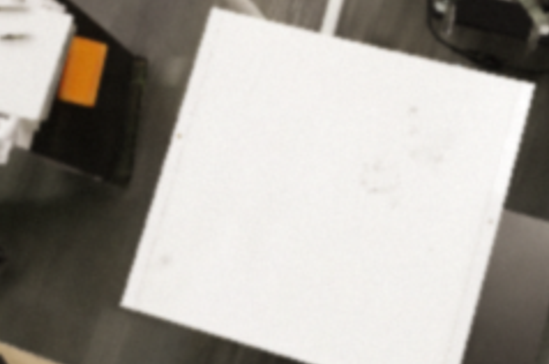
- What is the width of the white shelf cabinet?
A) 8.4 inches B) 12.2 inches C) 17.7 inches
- B) 12.2 inches
